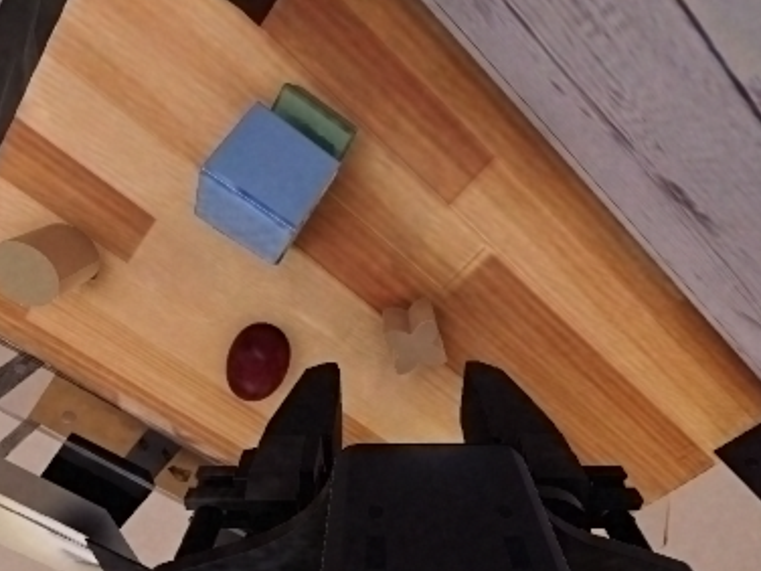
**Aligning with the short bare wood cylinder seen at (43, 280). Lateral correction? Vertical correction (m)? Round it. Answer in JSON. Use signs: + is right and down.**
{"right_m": -0.15, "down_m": -0.02}

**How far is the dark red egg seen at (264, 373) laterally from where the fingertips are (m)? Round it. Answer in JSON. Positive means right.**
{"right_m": -0.06}

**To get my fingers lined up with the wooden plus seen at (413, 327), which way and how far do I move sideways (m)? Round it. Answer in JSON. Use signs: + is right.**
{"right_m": 0.01}

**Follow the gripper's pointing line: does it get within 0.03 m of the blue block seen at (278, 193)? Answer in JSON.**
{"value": false}

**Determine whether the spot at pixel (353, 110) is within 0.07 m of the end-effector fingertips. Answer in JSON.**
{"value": false}

